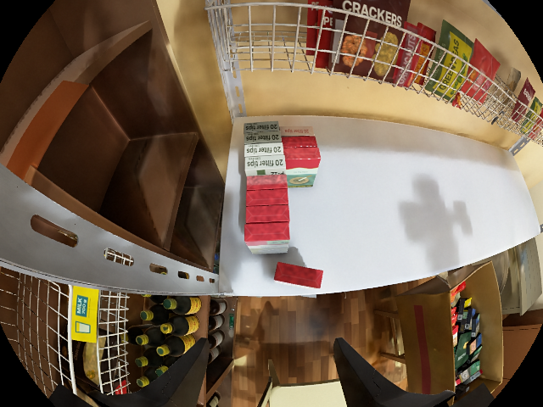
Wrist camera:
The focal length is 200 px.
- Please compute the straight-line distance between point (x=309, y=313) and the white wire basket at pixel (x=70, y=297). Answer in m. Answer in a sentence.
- They're about 1.150 m apart.
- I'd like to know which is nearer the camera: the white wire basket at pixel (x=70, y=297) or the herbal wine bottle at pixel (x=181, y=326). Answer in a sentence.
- That's the white wire basket.
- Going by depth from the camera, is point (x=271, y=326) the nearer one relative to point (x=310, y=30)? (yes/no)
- no
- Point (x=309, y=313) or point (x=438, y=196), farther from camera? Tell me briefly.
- Looks like point (x=309, y=313).
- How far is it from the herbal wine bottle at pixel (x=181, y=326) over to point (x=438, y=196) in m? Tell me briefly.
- Around 0.718 m, point to point.
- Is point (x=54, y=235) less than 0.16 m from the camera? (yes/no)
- no
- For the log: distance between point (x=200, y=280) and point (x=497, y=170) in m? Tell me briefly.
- Looks like 1.114 m.
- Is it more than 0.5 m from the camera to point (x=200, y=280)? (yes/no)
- yes
